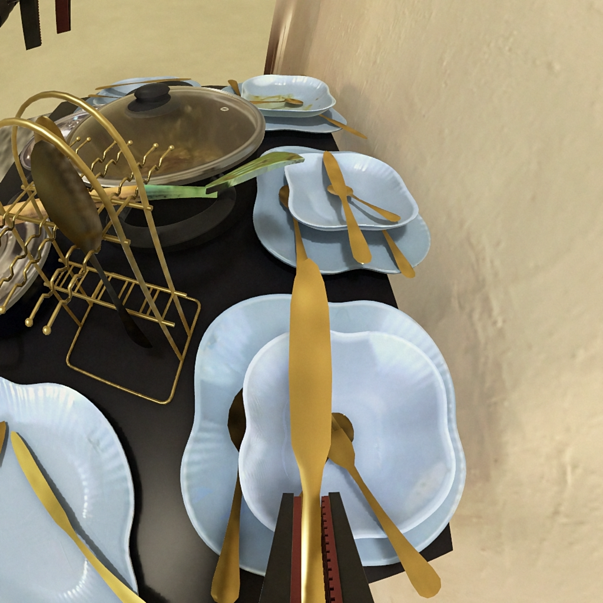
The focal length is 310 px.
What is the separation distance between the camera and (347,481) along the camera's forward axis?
0.230 meters

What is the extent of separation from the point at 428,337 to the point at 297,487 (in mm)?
195

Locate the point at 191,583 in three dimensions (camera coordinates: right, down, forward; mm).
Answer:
(-89, 229, 163)

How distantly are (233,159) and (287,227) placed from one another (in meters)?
0.130

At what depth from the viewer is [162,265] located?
0.184 meters

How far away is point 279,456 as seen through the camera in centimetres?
22.5

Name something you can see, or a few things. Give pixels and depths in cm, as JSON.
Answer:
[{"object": "large gold spoon", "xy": [225, 566], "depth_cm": 15.8}, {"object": "gold cutlery handle", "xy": [396, 253], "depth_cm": 36.6}, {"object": "gold cutlery rack", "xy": [92, 179], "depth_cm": 9.7}, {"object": "gold knife", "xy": [335, 173], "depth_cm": 39.2}]

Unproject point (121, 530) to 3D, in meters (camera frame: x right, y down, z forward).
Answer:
(-0.137, 0.174, 0.160)

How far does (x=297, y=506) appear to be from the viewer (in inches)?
3.98

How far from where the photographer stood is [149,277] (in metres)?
0.300

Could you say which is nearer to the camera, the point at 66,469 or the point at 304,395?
the point at 304,395

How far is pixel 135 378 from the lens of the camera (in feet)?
0.803

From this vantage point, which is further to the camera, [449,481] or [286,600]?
[449,481]

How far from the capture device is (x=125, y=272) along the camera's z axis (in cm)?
29.6

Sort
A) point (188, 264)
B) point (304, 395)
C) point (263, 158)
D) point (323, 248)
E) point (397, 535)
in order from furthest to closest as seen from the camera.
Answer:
point (323, 248) → point (188, 264) → point (263, 158) → point (397, 535) → point (304, 395)

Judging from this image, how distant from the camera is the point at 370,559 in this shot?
0.600ft

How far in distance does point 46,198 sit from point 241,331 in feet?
0.659

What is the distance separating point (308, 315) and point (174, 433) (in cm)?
17.1
